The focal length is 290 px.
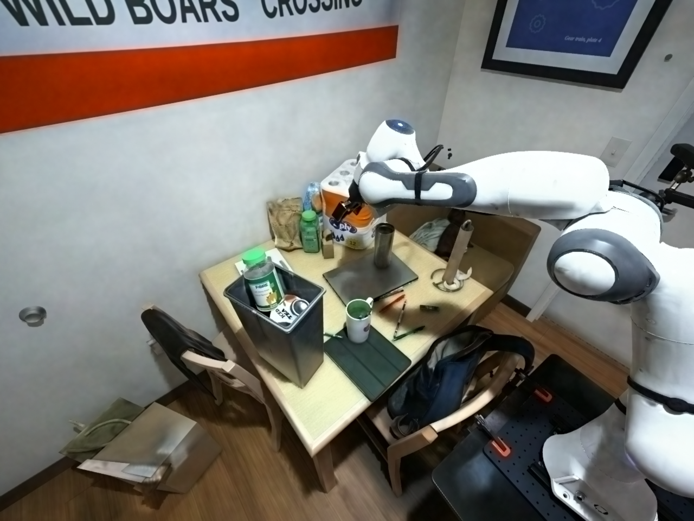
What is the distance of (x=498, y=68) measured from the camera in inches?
57.23

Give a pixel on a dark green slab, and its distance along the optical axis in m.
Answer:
(372, 355), 0.981 m

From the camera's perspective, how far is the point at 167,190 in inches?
40.65

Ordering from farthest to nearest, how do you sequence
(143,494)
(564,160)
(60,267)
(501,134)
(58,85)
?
1. (501,134)
2. (143,494)
3. (60,267)
4. (58,85)
5. (564,160)

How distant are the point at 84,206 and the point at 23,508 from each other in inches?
57.36

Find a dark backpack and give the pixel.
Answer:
(457, 361)

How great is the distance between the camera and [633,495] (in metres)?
0.588

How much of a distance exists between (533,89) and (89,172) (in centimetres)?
184.1

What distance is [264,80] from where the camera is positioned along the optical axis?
1.046 metres

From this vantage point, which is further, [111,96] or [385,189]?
[111,96]

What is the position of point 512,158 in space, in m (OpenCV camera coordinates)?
(0.271, -0.166, 0.475)

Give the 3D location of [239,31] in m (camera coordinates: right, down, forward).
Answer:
(-0.340, -0.721, 0.916)

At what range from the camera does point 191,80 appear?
0.908 metres

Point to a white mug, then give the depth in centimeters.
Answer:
(355, 307), 99.2 centimeters

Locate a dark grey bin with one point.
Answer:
(295, 361)

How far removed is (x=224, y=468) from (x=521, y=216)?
1648mm

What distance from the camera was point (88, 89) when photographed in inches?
30.54

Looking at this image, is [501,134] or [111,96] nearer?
[111,96]

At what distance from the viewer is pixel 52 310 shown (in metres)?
0.998

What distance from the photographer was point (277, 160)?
49.15 inches

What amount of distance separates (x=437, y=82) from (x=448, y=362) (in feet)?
4.979

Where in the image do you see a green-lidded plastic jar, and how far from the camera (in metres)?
(261,280), 0.738 metres
